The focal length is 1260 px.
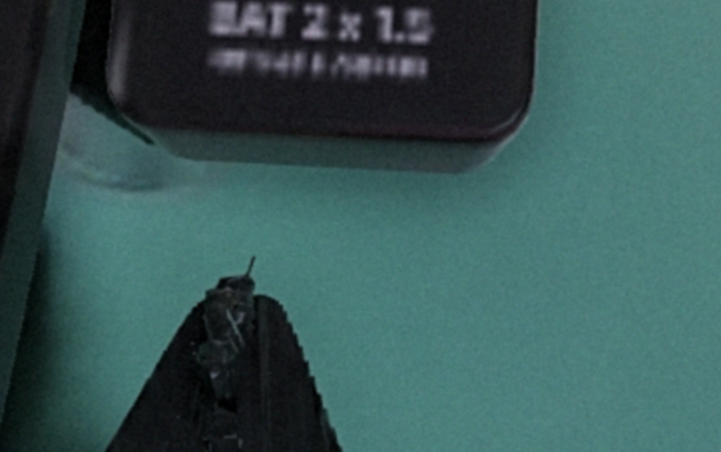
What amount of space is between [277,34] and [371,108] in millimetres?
13

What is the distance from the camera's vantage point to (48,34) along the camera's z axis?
0.137m

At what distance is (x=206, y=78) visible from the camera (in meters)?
0.133

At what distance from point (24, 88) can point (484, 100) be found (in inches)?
1.91

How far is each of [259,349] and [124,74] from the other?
0.056 metres

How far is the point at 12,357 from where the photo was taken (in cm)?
13.8

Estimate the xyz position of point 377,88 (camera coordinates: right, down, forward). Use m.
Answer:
(0.002, -0.014, 0.132)

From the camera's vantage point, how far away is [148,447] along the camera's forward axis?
0.073m

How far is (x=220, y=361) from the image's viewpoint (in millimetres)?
79

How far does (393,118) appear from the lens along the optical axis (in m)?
0.131

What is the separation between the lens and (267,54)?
133mm

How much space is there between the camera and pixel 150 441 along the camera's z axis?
7.4cm

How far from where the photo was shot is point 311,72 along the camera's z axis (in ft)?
0.434

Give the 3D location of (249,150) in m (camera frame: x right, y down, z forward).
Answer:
(-0.012, -0.008, 0.139)

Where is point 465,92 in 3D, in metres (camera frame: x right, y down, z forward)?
(0.011, -0.014, 0.131)
